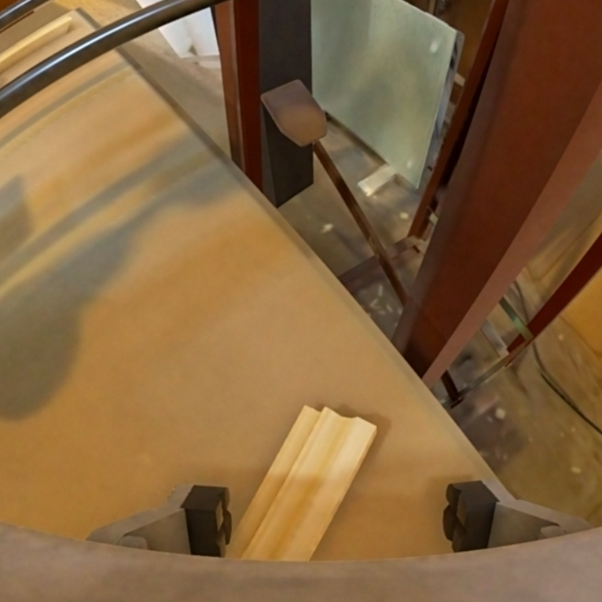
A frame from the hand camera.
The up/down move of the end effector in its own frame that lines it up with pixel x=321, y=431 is 22 millimeters up.
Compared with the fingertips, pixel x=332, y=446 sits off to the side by 2 millimeters to the left.
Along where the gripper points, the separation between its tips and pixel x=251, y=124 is 280 millimeters.
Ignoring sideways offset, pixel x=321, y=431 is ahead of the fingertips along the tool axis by 7 millimeters.
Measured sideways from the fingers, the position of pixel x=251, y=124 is 67 millimeters to the left.
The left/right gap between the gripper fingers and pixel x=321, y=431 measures 5 millimeters to the left.
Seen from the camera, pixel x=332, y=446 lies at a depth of 119 millimeters.
